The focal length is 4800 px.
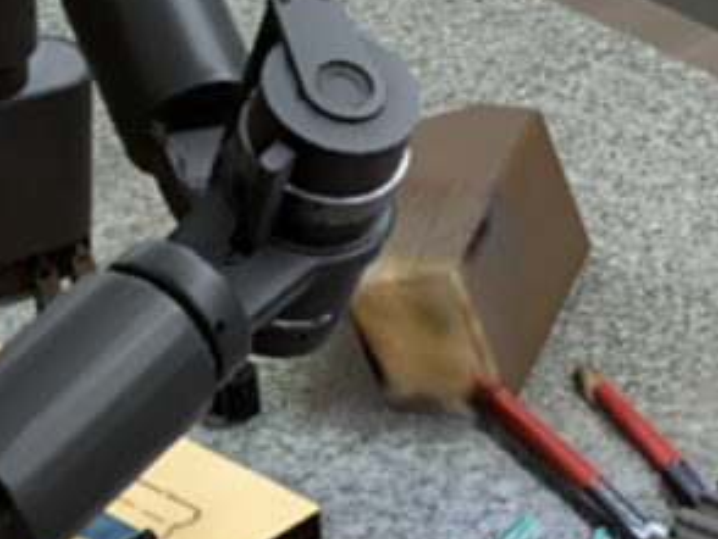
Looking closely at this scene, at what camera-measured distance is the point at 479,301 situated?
2.402 m

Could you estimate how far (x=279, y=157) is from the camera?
6.191 ft

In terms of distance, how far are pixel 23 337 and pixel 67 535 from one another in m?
0.082

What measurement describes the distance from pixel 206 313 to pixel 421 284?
0.520m

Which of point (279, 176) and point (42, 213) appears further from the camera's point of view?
point (42, 213)

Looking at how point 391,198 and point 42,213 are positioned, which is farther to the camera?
point 42,213

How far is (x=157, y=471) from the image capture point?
2.370m

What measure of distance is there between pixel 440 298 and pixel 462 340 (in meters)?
0.026

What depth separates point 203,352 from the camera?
73.37 inches

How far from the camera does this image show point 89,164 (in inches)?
88.86

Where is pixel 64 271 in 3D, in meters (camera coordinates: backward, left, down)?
(-2.295, 0.140, 0.001)

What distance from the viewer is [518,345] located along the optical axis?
2441 mm

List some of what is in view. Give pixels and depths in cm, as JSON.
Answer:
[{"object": "red handled end nippers", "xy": [553, 454], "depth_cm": 236.3}]

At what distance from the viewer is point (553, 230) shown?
2506 millimetres

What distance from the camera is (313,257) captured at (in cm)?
193.2

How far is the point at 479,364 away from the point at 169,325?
56.5 centimetres

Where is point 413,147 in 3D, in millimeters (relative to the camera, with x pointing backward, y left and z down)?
(-2516, -29, -64)

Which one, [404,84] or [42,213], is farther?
[42,213]
